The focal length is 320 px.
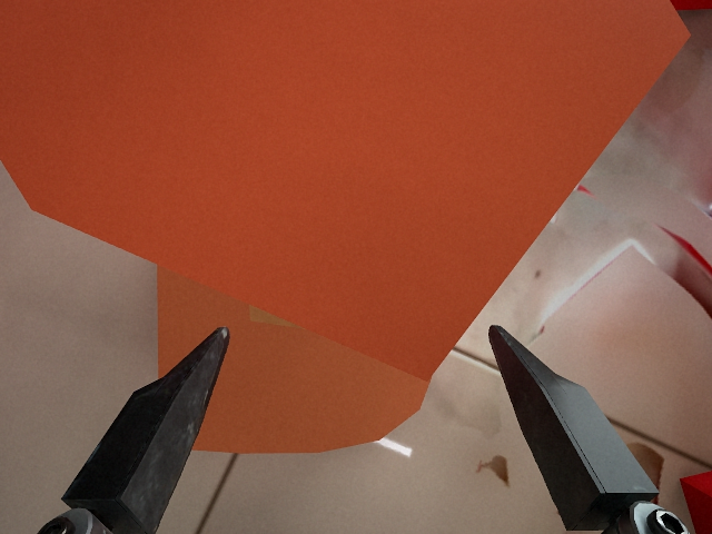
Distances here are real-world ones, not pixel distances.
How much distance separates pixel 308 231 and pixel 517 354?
3.31 inches

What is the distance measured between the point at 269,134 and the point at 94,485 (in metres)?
0.117

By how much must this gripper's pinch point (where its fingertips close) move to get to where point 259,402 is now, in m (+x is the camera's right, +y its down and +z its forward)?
(-0.064, 0.070, 0.074)

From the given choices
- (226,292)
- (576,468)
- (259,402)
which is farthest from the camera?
(259,402)

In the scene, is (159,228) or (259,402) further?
(259,402)

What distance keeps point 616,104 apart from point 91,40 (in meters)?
0.213

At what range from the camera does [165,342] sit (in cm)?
20.9

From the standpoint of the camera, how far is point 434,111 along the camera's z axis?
126mm

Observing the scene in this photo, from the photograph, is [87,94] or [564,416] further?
[87,94]

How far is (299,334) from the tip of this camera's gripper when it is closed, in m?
0.091

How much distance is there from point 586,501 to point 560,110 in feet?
0.429

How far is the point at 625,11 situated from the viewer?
13.0 cm

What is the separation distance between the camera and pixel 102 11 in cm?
12.9

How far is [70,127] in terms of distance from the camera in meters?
0.125

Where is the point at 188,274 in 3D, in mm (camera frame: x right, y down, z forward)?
(-63, 3, 119)

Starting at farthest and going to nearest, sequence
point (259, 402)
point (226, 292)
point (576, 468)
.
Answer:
point (259, 402), point (226, 292), point (576, 468)

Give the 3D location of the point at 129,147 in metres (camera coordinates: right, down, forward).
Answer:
(-0.089, -0.047, 0.124)

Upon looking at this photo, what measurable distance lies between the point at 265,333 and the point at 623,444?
183 millimetres

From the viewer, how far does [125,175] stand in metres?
0.123

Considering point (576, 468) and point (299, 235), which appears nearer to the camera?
point (576, 468)

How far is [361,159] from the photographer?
124 mm

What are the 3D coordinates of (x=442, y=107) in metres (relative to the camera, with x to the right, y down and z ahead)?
(0.034, -0.064, 0.126)

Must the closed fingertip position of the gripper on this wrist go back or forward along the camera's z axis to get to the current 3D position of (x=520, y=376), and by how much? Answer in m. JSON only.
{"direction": "back", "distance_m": 0.032}

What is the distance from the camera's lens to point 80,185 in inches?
4.82

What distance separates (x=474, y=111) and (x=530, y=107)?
0.073ft

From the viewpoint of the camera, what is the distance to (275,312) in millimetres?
118

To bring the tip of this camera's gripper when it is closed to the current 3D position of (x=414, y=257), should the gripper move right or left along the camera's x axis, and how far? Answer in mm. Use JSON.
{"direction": "right", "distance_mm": 21}
